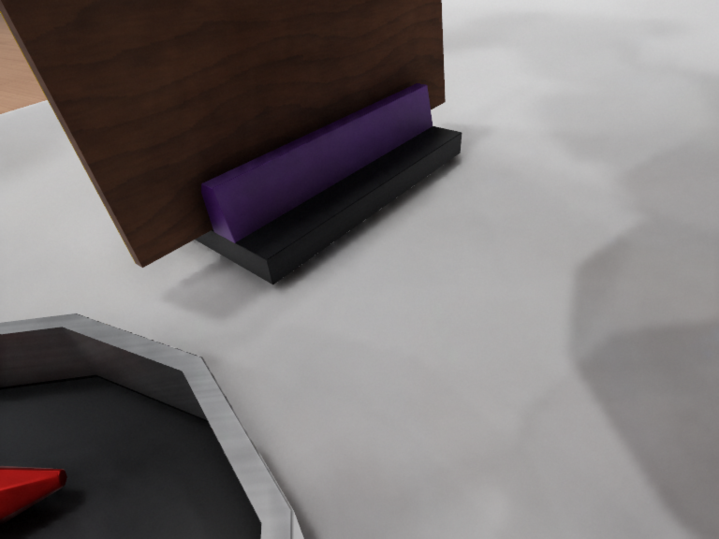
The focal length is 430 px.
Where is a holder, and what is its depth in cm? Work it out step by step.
Position in the image: (253, 232)
Edges: (295, 139), (356, 225)
Apparent span = √((356 - 295)² + (225 - 139)²) = 105 px
Real span ≈ 2.7 cm
Depth = focal length · real span / apparent span = 430 · 2.7 / 105 = 11.1 cm
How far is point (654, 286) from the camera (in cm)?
9.0
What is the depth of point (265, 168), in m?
0.100
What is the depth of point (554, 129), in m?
0.159
